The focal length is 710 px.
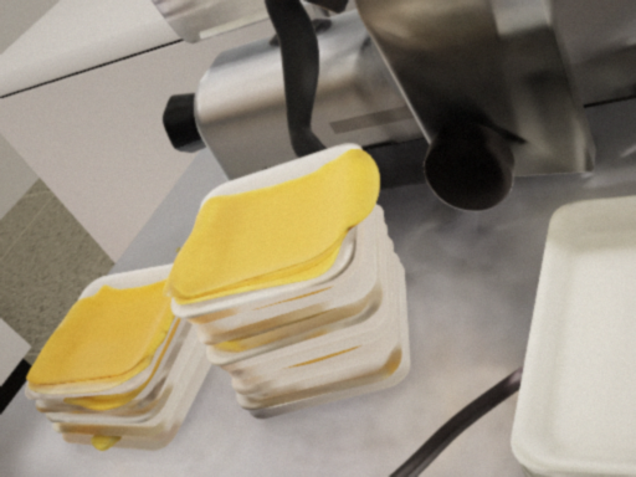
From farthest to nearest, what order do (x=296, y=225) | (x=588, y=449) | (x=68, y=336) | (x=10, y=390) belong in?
(x=10, y=390)
(x=68, y=336)
(x=296, y=225)
(x=588, y=449)

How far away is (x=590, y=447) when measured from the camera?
37.8 centimetres

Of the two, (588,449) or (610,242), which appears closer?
(588,449)

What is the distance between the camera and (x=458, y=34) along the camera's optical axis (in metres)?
0.51

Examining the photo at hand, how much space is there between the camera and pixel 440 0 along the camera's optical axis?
49.7 centimetres

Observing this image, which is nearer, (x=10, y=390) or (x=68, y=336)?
(x=68, y=336)

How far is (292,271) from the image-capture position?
0.42 metres

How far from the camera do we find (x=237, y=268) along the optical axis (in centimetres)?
46.0

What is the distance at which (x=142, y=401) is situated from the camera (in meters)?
0.52

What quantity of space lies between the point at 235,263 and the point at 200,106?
0.28 metres

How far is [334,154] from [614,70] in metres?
0.21

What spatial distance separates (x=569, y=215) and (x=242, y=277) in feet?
0.75

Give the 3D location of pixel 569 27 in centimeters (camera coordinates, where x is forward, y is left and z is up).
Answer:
(57.0, -20.1, 16.8)

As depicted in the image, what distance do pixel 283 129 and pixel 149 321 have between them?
0.716 ft

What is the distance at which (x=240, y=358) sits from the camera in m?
0.46

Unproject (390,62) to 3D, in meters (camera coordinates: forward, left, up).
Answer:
(0.546, -0.056, 0.134)

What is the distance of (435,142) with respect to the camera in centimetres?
54.1
